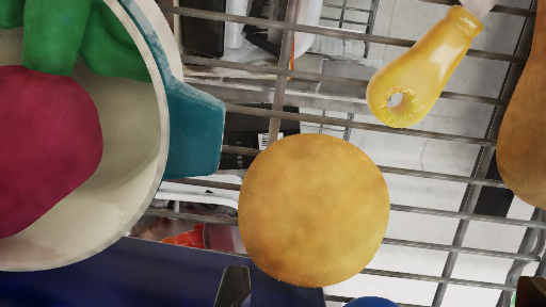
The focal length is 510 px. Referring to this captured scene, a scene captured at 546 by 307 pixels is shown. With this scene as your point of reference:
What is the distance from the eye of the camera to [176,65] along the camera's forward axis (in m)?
0.20

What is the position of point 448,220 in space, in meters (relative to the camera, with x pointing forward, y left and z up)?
(1.100, -0.377, -0.143)

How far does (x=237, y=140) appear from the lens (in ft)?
2.43

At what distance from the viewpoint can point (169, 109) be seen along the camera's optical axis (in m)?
0.18

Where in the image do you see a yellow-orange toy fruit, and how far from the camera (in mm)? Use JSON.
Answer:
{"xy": [315, 214], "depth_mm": 187}

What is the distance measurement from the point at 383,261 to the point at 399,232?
0.08 m

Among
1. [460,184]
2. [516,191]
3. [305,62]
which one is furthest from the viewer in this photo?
[460,184]

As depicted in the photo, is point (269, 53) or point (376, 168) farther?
point (269, 53)

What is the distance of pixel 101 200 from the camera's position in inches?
9.17

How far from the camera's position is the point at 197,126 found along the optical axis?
0.586 feet

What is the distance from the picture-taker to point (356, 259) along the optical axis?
19.9 centimetres

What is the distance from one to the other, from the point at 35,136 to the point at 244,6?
406mm

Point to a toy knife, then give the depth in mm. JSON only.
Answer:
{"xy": [426, 58], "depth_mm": 209}

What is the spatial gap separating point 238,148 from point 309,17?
417 millimetres

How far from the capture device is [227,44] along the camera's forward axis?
22.38 inches

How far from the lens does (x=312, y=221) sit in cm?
18.7

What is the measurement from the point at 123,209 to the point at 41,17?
0.08m

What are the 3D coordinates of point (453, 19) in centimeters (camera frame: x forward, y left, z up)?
(20.6, -7.3, 5.4)

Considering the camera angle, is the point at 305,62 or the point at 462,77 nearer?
the point at 305,62
